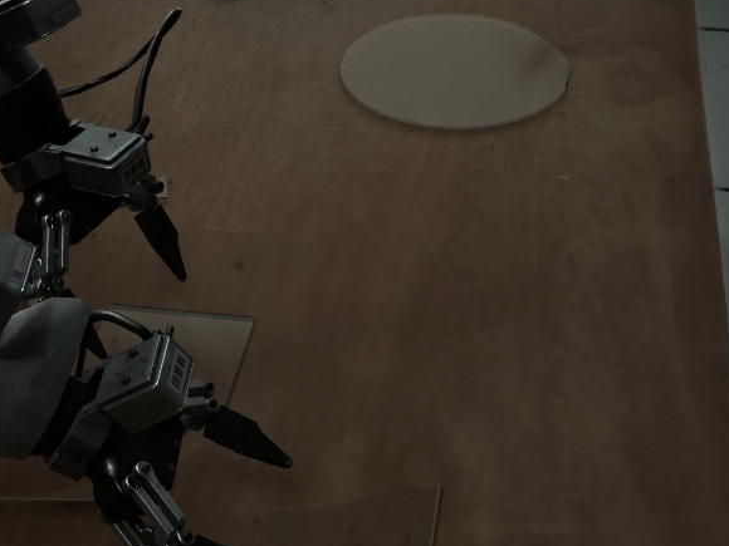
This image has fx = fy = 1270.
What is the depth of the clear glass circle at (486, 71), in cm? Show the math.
Physical size ~ 22.3 cm
Opposite edges: (340, 71), (569, 71)
Size in the image = 569 - 340 = 229 px
Distance = focal length * physical size / size in the image = 1270 * 22.3 / 229 = 123.7 cm
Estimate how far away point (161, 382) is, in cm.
68.0
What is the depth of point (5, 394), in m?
0.683
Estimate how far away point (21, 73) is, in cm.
83.2
